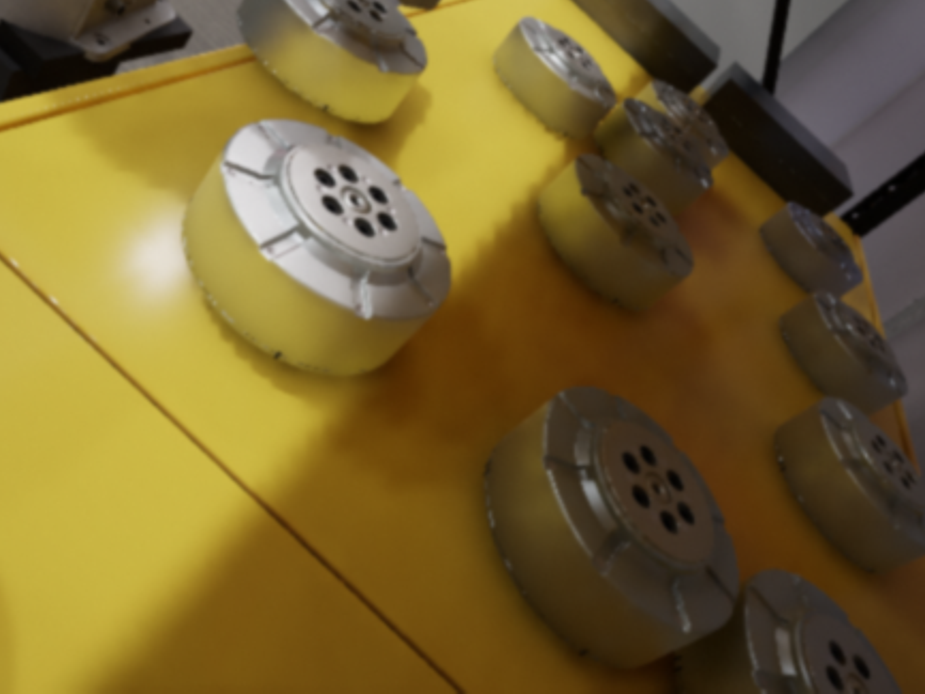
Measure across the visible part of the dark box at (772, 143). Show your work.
Real size ≈ 18.7 cm
Opposite edges: (711, 85), (839, 206)
Size in the image = √((839 - 711)² + (206 - 85)²) = 176 px
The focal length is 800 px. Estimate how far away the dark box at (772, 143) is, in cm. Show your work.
Distance = focal length × real size / size in the image = 800 × 18.7 / 176 = 85.0 cm
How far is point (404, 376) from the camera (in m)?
0.297
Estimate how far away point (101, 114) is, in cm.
28.7
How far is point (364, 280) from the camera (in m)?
0.260
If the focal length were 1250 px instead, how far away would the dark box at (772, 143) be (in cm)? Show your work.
Distance = focal length × real size / size in the image = 1250 × 18.7 / 176 = 132.8 cm
